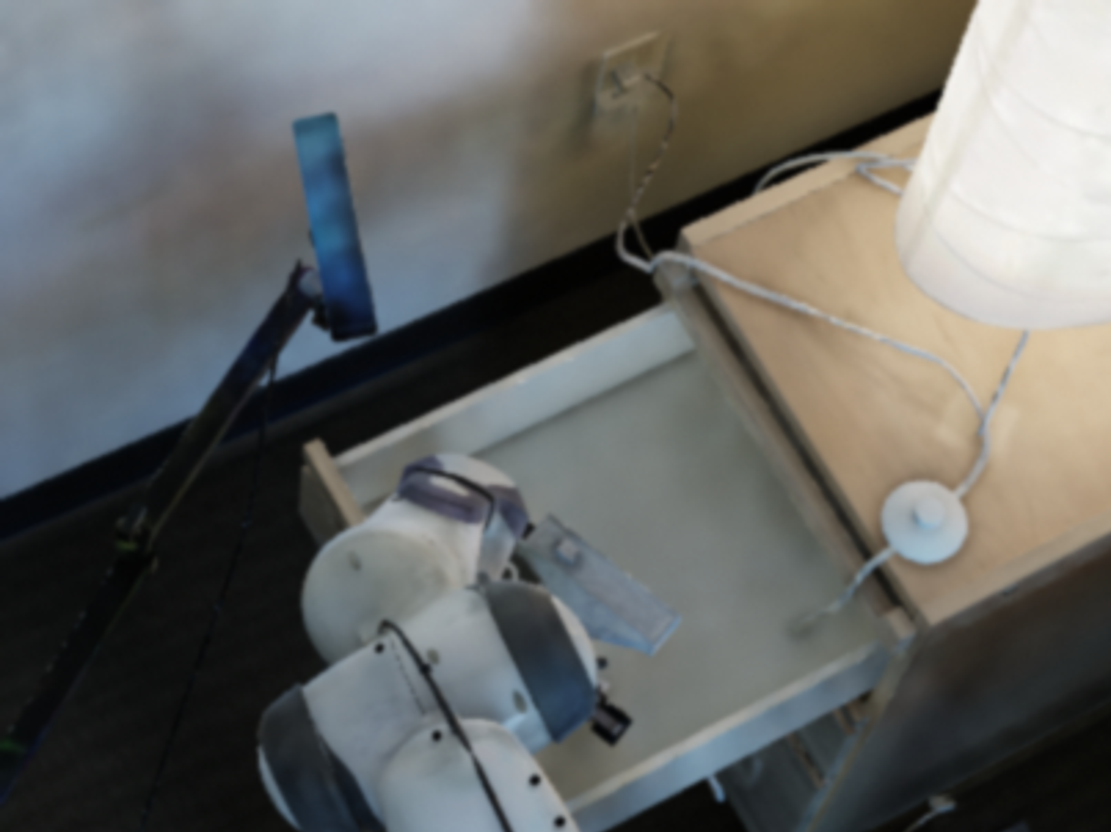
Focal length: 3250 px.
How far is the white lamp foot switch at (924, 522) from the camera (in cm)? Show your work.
True size: about 6.9 cm
Endpoints: (882, 522), (967, 522)
Size in the image = 967 - 882 = 85 px
Distance from the camera = focal length * true size / size in the image = 3250 * 6.9 / 85 = 263.8 cm
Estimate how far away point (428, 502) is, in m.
2.221
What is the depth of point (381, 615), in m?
2.050
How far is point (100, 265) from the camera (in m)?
2.864
